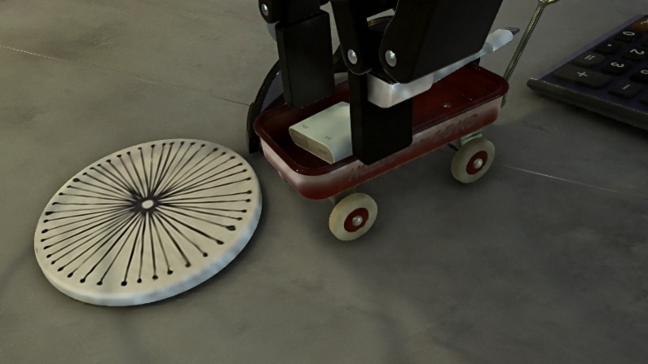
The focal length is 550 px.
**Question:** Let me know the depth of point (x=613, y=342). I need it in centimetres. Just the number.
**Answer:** 19.3

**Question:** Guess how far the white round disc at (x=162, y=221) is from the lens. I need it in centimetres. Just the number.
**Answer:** 23.7

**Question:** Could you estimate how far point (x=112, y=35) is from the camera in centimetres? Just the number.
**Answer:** 41.7

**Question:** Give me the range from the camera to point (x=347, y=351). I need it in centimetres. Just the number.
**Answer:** 19.4

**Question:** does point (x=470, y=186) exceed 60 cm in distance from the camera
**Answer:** nope

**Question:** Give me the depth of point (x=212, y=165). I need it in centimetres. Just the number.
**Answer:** 26.4

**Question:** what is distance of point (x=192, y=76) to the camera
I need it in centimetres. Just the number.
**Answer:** 35.3

